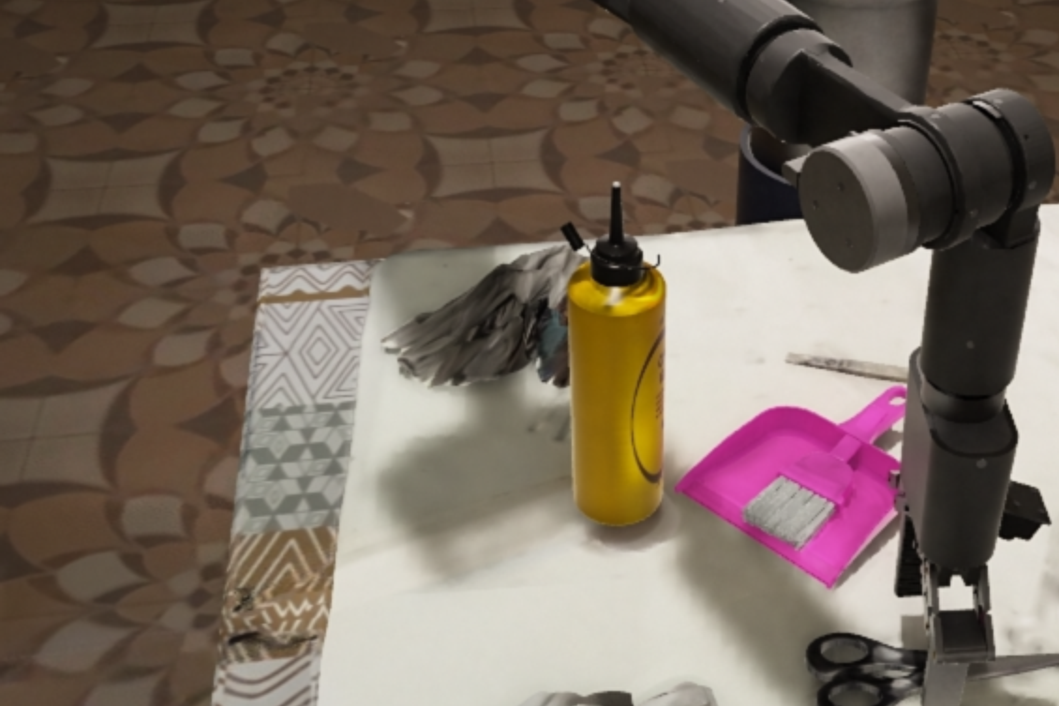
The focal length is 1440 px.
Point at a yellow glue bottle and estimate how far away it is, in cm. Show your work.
Location: (606, 455)
Edge pixels: (569, 393), (663, 393)
Size in pixels = 663 − 569 = 94 px
True size ≈ 5.9 cm
Depth = focal length × true size / size in pixels = 1440 × 5.9 / 94 = 90.4 cm
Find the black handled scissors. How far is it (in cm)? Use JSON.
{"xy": [851, 680], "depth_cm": 85.6}
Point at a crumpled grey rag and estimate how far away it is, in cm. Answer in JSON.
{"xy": [432, 345], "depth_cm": 108.7}
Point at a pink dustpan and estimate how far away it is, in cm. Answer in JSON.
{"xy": [733, 457], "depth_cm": 101.5}
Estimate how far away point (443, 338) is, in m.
1.089
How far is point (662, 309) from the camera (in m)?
0.878
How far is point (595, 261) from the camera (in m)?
0.859
